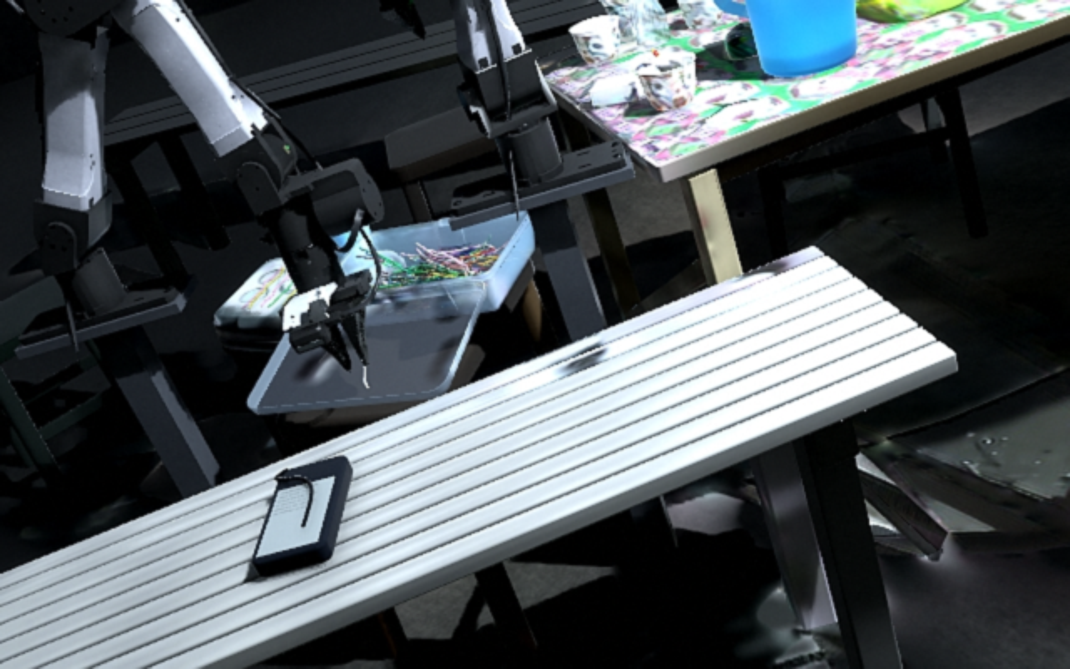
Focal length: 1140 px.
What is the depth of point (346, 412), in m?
1.330
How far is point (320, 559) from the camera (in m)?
1.020
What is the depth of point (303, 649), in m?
1.597
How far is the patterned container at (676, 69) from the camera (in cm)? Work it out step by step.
Actual size ≈ 6.2 cm
Opposite edges: (640, 81), (695, 81)
Size in the image = 695 - 640 = 55 px
Depth = focal length * actual size / size in the image = 1140 * 6.2 / 55 = 128.5 cm
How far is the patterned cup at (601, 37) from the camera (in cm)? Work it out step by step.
Actual size ≈ 5.9 cm
Opposite edges: (577, 46), (618, 32)
Size in the image = sqrt((618 - 577)^2 + (46 - 32)^2) = 43 px
Depth = focal length * actual size / size in the image = 1140 * 5.9 / 43 = 156.4 cm
